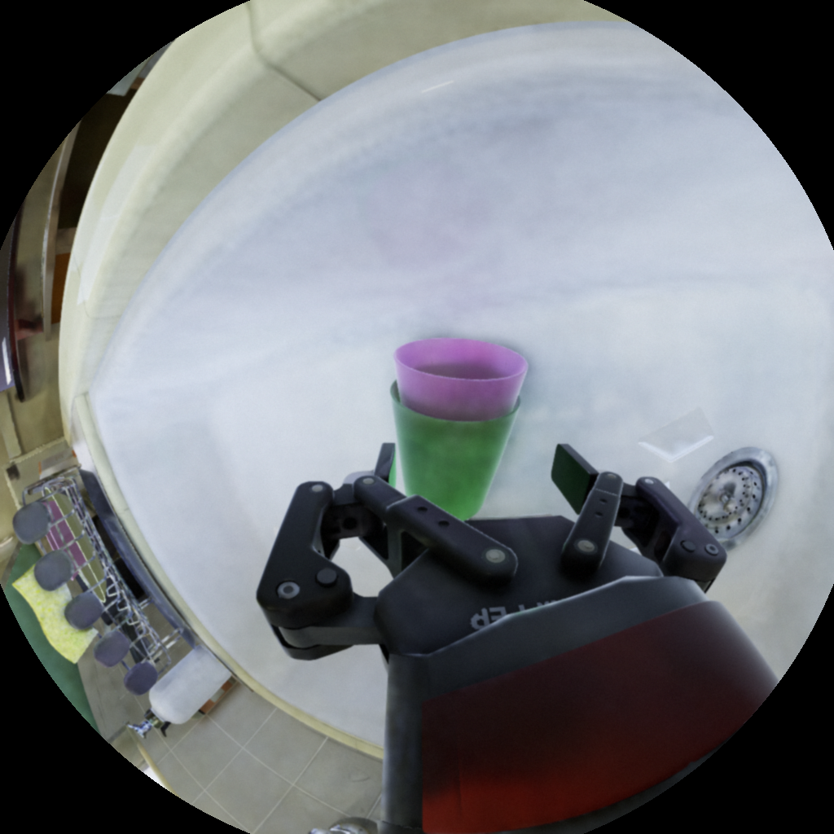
**Question:** Work out how far the gripper fingertips are from the spot at column 377, row 300.
**Answer:** 0.103 m

**Question:** how far in front of the tool tip is the spot at column 495, row 371, along the approach
**Answer:** 0.043 m

**Question:** Distance between end-effector fingertips and the spot at column 348, row 390?
**Answer:** 0.130 m

**Question:** Report the spot at column 495, row 371's offset above or below the gripper's aim line in the gripper's frame.
**Answer:** 0.037 m up

**Question:** Gripper needs to go left or right to reach the spot at column 495, row 371?
**Answer:** right

